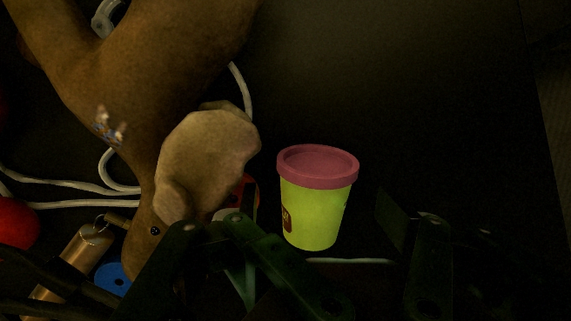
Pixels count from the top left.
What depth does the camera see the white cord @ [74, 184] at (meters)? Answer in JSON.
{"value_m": 0.183}
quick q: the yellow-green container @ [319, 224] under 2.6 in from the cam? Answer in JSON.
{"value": false}
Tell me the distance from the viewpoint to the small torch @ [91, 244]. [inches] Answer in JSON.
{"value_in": 7.1}
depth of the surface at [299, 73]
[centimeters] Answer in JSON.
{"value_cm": 17.1}
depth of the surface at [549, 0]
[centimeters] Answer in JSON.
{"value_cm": 62.4}
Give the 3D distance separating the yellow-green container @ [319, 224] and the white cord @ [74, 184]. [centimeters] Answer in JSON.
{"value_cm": 16.5}
